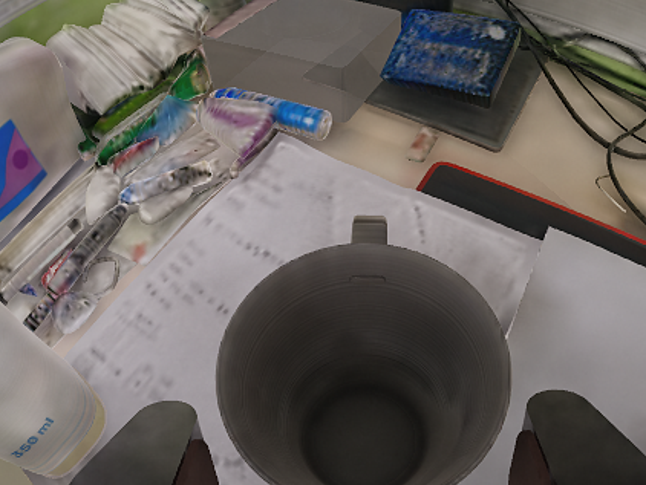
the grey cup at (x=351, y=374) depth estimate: 8.0 inches
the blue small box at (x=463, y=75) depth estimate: 13.1 inches
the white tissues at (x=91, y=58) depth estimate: 12.3 inches
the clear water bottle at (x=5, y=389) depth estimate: 5.5 inches
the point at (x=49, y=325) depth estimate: 10.0 inches
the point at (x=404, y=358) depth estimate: 7.2 inches
